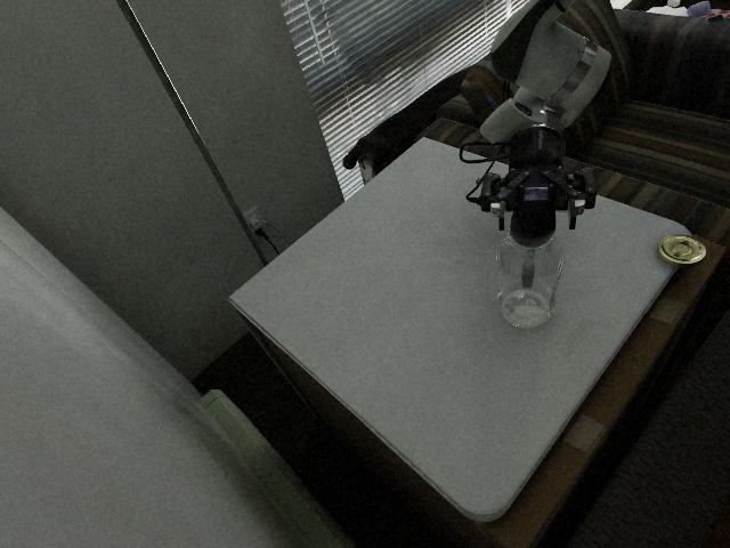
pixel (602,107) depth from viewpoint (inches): 50
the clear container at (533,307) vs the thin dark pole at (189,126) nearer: clear container
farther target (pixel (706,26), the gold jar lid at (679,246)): pixel (706,26)
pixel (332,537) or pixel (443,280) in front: pixel (443,280)
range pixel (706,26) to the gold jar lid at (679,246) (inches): 36
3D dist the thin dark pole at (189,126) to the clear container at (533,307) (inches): 25
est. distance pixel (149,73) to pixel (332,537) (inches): 43
